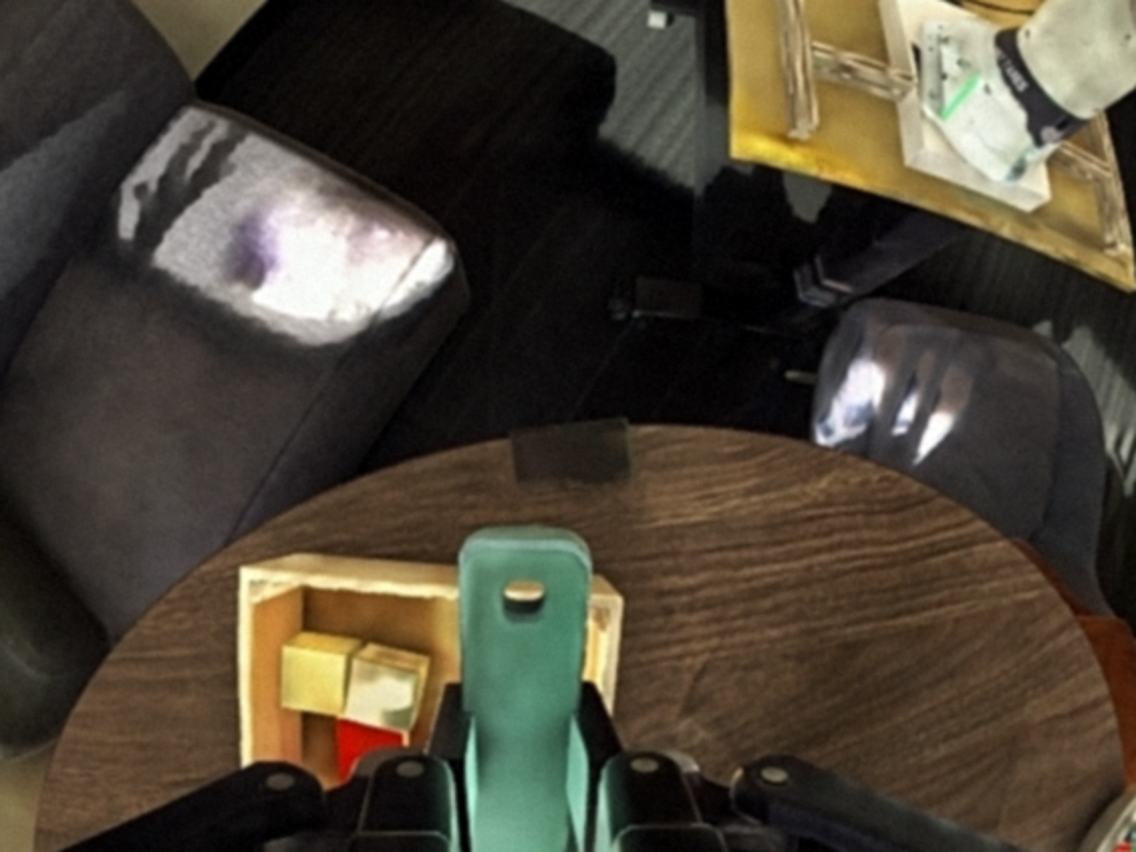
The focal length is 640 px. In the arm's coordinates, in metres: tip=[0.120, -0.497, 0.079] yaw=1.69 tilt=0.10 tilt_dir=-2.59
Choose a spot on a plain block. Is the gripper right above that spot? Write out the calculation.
Plain block: pixel (315, 665)
Where the gripper would land: (522, 614)
Gap right in the picture ≈ -0.081 m
Gap up in the picture ≈ -0.019 m
Picture right, in the arm's axes = (cos(yaw), sin(yaw)) = (cos(1.69), sin(1.69)) = (-0.119, 0.993)
Picture up, in the arm's axes = (-sin(yaw), cos(yaw)) = (-0.993, -0.119)
Move = gap right × picture right + gap up × picture up = -0.081 × (-0.119, 0.993) + (-0.019) × (-0.993, -0.119) = (0.029, -0.078) m
Target = tip + move = (0.120, -0.497) + (0.029, -0.078) = (0.149, -0.575) m
Distance to move = √(0.029² + (-0.078)²) = 0.083 m
Lined up (within 0.02 m)? 0.083 ≥ 0.02, so no
